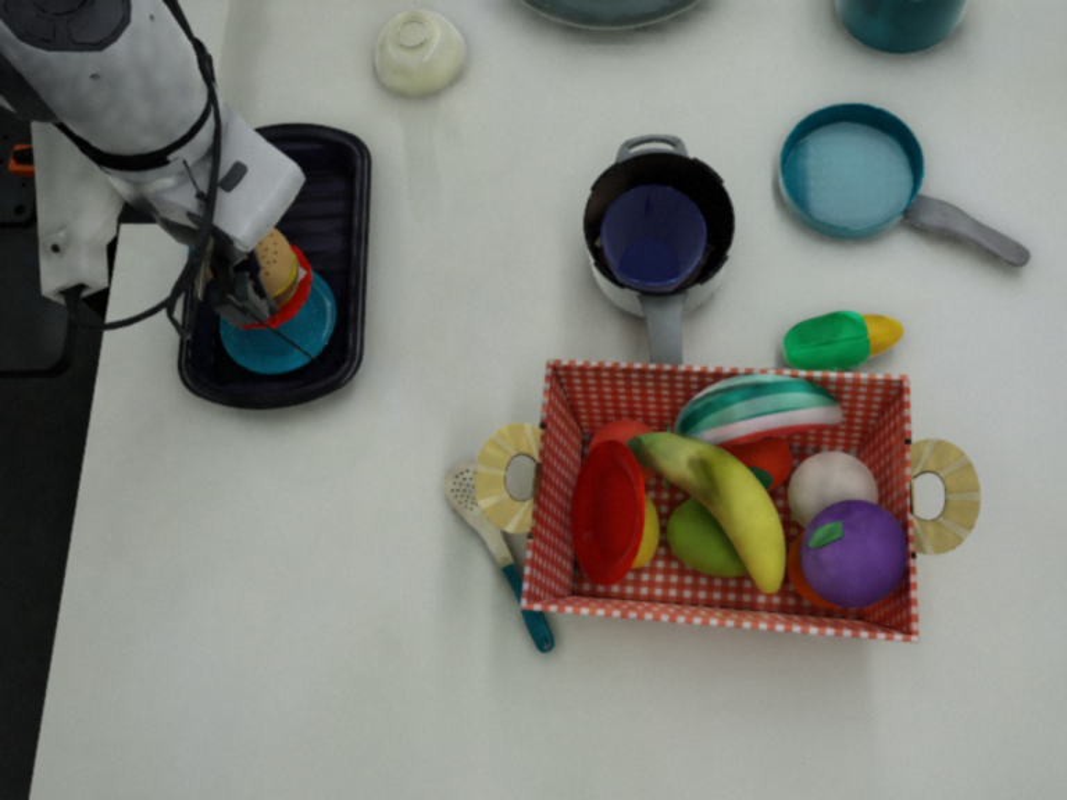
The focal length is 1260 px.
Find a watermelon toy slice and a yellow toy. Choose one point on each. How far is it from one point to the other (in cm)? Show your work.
Watermelon toy slice: at (739, 417), depth ≈ 87.0 cm
Yellow toy: at (664, 449), depth ≈ 88.3 cm
Gap in the image plane ≈ 5.5 cm
Depth gap = 88.3 - 87.0 = 1.3 cm
Straight-line distance = √(gap in the image plane² + depth gap²) = √(5.5² + 1.3²) = 5.7 cm
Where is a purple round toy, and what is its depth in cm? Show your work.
Location: (855, 539)
Opposite edges: (800, 554), (907, 554)
Size in pixels = 907 - 800 = 107 px
True size ≈ 6.9 cm
Distance from the camera = focal length × true size / size in pixels = 1260 × 6.9 / 107 = 81.3 cm
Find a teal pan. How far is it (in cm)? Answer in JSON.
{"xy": [871, 164], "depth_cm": 103.3}
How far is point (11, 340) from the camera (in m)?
1.11
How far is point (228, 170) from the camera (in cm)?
77.8
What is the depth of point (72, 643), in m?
0.99
